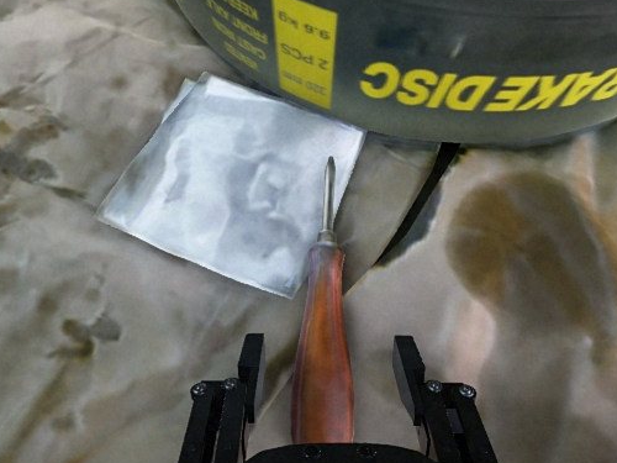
- lens-to-orange handled screwdriver @ <320, 415> distance: 0.172m
- the spot at <140, 353> camera depth: 0.203m
- distance camera to the white square sheet @ <222, 147>: 0.227m
- the spot at <310, 99> to the orange handled screwdriver @ <320, 415> straight line: 0.150m
- the spot at <604, 331> z distance from camera: 0.190m
